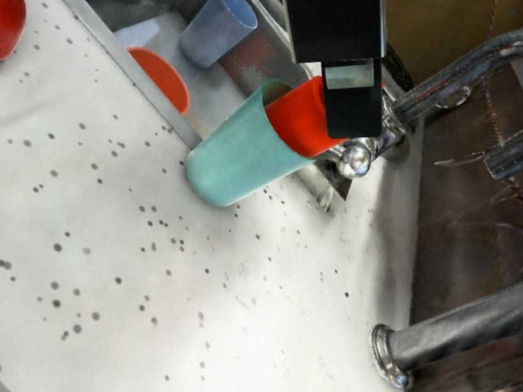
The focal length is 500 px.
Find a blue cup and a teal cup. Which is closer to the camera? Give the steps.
Blue cup: pixel (234, 25), depth ≈ 43.8 cm
Teal cup: pixel (240, 159), depth ≈ 24.9 cm
Comparison: 24.9 < 43.8
Answer: teal cup
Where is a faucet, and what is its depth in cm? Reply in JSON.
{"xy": [461, 74], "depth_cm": 33.9}
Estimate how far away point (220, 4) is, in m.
0.432
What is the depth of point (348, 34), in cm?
16.1
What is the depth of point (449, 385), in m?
0.317
